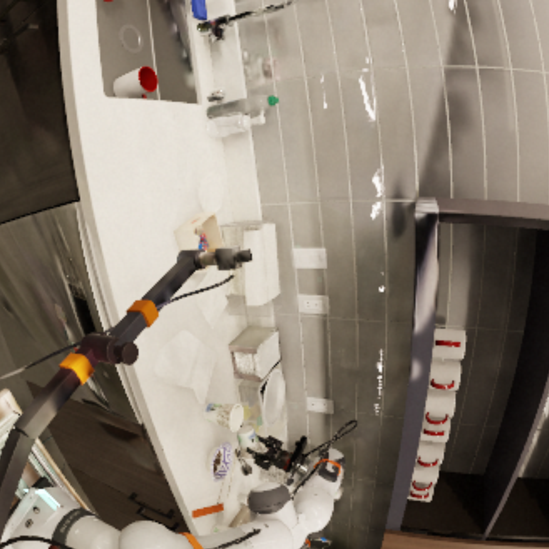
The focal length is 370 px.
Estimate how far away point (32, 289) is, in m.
0.953
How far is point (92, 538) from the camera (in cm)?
57.9
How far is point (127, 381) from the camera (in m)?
0.905
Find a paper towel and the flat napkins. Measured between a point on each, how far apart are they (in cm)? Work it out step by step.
Paper towel: at (257, 241), depth ≈ 106.9 cm
Flat napkins: at (212, 312), depth ≈ 115.8 cm
Offset across the image ≈ 25.5 cm
Depth offset = 115.8 − 106.9 = 8.9 cm
Distance = √(offset across the image² + depth offset²) = √(25.5² + 8.9²) = 27.0 cm
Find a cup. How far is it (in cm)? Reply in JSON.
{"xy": [132, 85], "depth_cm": 84.8}
